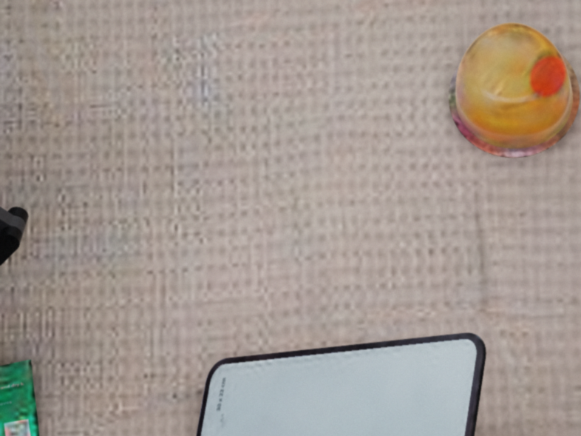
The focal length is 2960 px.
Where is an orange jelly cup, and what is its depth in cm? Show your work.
Pixel: (505, 102)
Endpoints: (467, 48), (559, 140)
Size in pixels = √((559 − 467)² + (140 − 48)²) = 130 px
True size ≈ 8.4 cm
Depth = focal length × true size ÷ size in pixels = 2960 × 8.4 ÷ 130 = 191.3 cm
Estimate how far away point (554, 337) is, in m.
1.831
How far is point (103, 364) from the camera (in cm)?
184.3
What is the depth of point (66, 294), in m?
1.859
